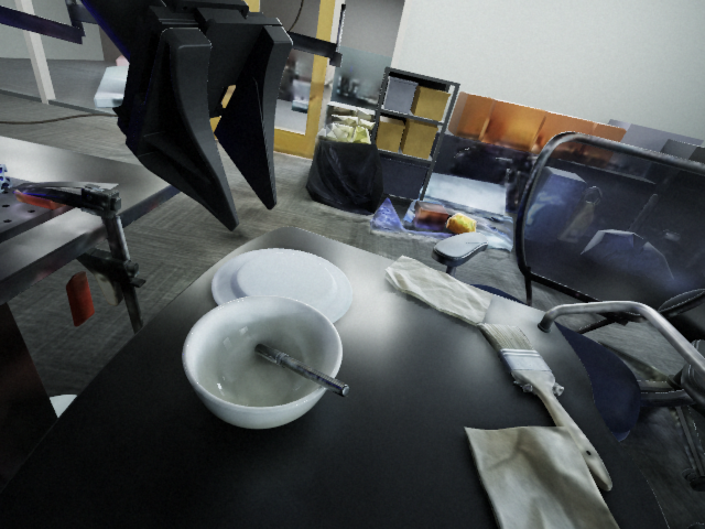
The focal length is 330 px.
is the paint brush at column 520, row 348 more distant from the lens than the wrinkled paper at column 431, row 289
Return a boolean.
False
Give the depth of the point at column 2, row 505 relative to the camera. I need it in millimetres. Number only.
212
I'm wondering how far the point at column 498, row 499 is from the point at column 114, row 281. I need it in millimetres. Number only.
467
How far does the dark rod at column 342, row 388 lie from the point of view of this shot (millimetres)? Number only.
235
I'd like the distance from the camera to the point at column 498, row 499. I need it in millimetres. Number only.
268
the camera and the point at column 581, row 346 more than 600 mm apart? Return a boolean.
True
